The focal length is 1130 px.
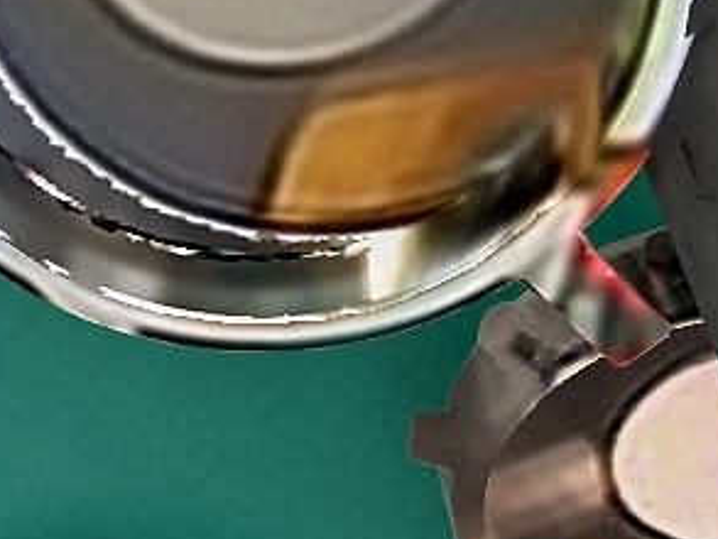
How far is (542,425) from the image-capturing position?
109 millimetres

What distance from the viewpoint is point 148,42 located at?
0.215 ft

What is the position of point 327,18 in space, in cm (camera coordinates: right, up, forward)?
(-0.2, 1.5, 6.5)

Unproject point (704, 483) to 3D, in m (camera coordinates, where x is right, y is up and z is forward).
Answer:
(0.031, -0.019, 0.114)

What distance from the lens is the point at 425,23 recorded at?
0.216 ft

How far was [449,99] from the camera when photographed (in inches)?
2.70

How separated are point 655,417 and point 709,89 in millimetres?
57

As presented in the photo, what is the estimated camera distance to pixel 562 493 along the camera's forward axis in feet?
0.376

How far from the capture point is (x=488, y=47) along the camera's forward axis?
0.219ft

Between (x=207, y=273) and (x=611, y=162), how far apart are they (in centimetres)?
2.5

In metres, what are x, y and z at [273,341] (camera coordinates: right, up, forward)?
(-0.005, -0.004, 0.070)

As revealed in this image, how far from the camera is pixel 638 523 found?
117mm

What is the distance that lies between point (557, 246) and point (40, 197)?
3.2 centimetres

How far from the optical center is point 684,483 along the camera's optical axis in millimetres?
114

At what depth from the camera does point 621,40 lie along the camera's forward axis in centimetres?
6.4
